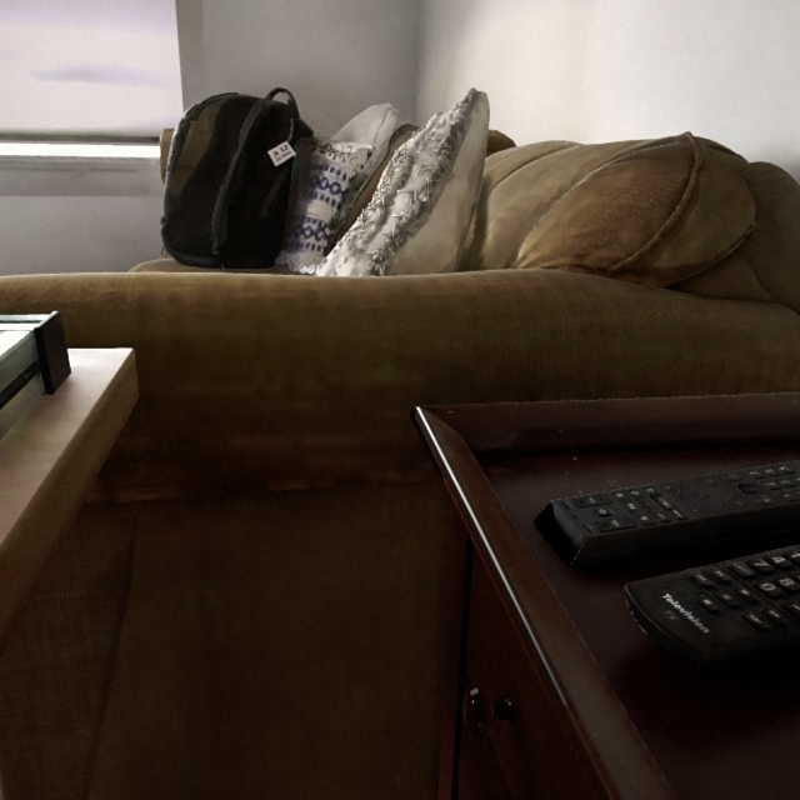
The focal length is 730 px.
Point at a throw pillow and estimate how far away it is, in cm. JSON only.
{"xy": [416, 195], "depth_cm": 85.7}
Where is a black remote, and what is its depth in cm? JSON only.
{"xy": [683, 618], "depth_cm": 28.5}
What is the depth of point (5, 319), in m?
0.414
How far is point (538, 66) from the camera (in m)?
1.631
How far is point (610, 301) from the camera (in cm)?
72.4
